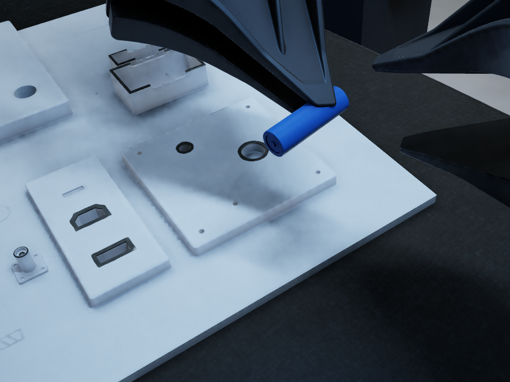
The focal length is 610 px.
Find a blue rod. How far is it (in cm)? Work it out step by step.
Position in the image: (292, 123)
Opposite edges: (267, 148), (344, 93)
Size in pixels = sqrt((344 - 267)**2 + (148 - 93)**2) = 95 px
Physical size ~ 5.1 cm
Depth = focal length * physical size / size in pixels = 610 * 5.1 / 95 = 32.7 cm
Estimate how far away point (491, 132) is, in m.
0.263
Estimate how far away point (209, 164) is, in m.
0.422
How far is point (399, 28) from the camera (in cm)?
72.6
